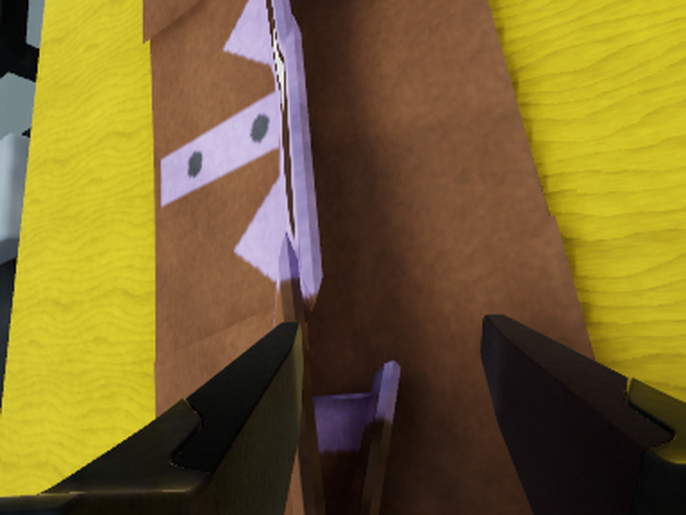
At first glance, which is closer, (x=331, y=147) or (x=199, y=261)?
(x=331, y=147)

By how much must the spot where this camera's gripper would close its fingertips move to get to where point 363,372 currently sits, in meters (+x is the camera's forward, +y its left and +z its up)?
(0.047, 0.004, -0.015)

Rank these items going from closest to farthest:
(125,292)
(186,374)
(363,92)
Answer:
(363,92)
(186,374)
(125,292)

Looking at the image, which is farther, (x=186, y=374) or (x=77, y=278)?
(x=77, y=278)

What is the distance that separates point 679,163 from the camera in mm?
120

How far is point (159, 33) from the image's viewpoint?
0.24 m

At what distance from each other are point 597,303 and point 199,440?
0.10 m

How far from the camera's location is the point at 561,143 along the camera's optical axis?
13.8cm

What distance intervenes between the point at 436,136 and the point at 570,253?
49mm

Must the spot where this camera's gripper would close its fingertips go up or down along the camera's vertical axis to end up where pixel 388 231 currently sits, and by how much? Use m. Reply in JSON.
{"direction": "up", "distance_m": 0.025}

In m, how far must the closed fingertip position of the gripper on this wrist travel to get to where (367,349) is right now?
0.05

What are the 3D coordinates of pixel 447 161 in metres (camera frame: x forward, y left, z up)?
(0.149, -0.029, 0.026)

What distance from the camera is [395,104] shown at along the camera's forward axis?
0.16 m

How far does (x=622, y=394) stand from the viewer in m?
0.07

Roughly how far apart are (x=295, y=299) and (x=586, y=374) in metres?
0.06

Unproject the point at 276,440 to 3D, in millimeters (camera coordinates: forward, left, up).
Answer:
(82, 10, -27)

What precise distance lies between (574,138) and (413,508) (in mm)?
103

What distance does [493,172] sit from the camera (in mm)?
140

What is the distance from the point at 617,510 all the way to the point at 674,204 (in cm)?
8.4

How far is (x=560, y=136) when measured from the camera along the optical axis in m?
0.14

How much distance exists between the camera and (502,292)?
0.13 m

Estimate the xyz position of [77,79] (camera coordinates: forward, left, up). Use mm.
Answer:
(316, 146, 99)

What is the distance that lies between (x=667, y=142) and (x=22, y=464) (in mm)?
317

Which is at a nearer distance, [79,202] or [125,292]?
[125,292]

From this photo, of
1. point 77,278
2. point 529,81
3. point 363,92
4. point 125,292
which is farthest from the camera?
point 77,278

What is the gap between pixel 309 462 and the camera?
0.11m

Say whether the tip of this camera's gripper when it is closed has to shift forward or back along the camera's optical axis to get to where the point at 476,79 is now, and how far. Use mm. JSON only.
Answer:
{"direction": "forward", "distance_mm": 38}
